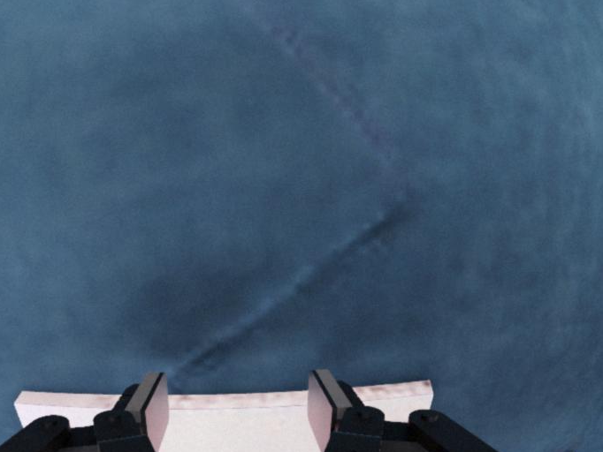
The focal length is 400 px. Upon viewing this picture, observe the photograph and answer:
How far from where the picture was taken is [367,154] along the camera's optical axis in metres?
0.16

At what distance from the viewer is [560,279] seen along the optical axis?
0.19 metres

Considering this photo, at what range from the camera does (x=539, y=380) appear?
0.21m

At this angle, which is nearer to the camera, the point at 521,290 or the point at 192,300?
the point at 192,300

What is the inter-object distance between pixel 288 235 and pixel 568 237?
0.508 ft

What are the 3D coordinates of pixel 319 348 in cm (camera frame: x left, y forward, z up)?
(-0.9, 17.6, -5.5)

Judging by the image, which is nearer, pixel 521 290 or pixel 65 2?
pixel 65 2

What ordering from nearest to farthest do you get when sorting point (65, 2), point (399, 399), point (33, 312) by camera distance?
point (65, 2) < point (33, 312) < point (399, 399)

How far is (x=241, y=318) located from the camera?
16.6 cm

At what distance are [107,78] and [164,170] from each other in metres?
0.04

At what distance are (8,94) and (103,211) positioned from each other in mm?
67

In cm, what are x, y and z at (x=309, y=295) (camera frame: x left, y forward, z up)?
(-0.3, 16.9, -2.9)

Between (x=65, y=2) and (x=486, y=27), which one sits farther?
(x=486, y=27)

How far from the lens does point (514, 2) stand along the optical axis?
157mm

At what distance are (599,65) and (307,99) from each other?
0.17 metres

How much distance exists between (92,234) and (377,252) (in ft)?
0.39

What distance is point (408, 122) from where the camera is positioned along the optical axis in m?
0.16

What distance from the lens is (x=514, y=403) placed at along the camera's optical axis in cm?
21.0

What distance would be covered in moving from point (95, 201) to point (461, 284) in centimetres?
16.7

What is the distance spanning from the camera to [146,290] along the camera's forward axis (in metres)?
0.16

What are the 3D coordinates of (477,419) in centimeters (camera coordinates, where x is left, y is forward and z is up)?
(-11.0, 20.6, -11.0)

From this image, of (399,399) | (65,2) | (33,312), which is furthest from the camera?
(399,399)

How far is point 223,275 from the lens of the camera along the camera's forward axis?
16.1 centimetres
